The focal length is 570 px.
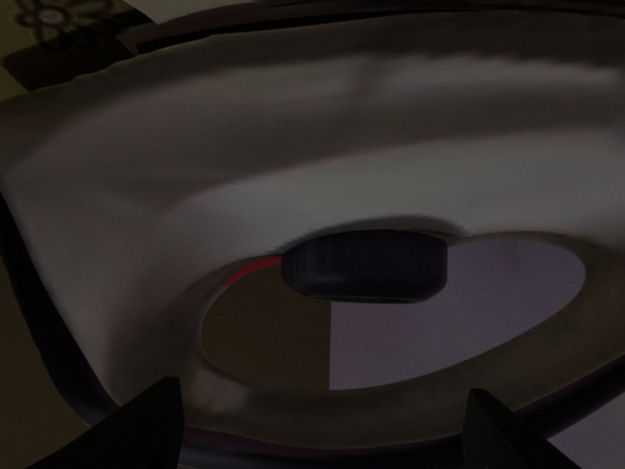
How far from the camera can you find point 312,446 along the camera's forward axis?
159mm

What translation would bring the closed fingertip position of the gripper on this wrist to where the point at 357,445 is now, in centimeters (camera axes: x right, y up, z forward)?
(1.0, -2.4, 4.3)

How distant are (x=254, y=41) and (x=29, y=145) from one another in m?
0.068

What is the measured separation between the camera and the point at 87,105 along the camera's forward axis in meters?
0.145

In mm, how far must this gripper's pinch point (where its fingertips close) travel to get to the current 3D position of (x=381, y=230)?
58

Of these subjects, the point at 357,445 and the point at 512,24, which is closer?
the point at 512,24

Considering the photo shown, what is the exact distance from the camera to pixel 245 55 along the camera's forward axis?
133 mm

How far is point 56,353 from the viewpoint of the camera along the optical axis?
166mm

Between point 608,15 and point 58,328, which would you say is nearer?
point 608,15

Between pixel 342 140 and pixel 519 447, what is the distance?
0.252 feet

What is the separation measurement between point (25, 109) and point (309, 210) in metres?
0.082

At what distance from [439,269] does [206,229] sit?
68 millimetres

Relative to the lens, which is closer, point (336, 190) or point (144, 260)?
point (336, 190)

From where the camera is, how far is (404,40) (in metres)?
0.131

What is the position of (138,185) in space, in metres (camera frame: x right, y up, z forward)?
(-0.045, 0.013, 0.145)

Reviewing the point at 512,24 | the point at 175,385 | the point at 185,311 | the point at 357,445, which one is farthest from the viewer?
the point at 185,311

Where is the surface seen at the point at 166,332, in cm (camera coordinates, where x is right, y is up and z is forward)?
(-4.5, -3.0, 17.3)

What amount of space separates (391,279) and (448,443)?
0.047m

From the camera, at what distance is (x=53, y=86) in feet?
0.502

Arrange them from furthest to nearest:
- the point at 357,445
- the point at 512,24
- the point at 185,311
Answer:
the point at 185,311 > the point at 357,445 > the point at 512,24

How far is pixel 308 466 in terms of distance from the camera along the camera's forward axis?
0.525 ft

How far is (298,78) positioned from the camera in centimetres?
13.2

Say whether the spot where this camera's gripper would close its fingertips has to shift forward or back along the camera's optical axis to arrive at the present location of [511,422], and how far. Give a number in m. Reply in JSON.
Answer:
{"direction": "back", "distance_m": 0.022}

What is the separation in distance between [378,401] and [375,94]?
8.6 cm

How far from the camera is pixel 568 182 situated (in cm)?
14.6

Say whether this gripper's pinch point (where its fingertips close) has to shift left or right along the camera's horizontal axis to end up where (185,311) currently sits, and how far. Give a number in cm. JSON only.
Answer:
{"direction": "left", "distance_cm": 4.2}

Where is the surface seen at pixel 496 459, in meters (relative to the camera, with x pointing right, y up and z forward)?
(0.030, -0.037, 0.092)
